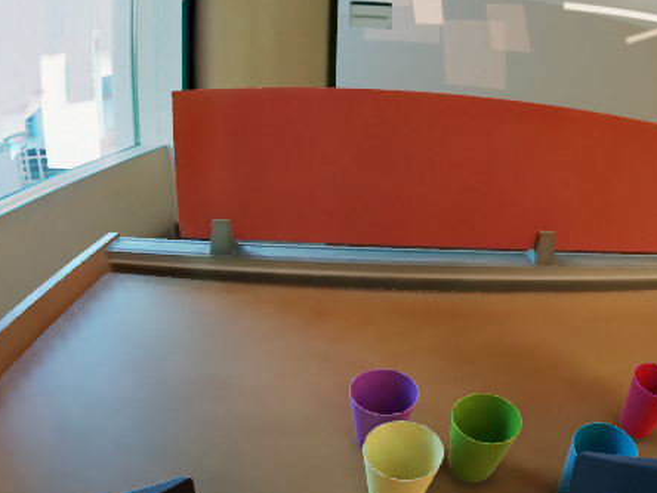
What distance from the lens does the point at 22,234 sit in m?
1.48

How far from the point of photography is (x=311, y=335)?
0.69m

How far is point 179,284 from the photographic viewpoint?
33.17 inches

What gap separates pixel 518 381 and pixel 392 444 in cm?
26.8

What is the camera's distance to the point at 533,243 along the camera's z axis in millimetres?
839

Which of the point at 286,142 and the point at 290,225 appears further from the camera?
the point at 290,225

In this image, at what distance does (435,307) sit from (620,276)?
0.48 metres

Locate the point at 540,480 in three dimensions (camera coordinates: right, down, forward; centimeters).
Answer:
(24.5, 27.8, 40.0)

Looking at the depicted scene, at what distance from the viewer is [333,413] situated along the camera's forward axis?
1.729 ft

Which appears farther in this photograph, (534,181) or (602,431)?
(534,181)

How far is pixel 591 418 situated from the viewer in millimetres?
480

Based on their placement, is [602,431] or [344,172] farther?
[344,172]

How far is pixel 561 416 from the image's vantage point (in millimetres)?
492

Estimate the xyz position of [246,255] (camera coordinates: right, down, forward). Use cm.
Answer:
(-17.0, 1.9, 86.2)

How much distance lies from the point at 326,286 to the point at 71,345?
513 mm

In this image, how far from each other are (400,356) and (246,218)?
420mm

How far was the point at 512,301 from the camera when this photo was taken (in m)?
0.79
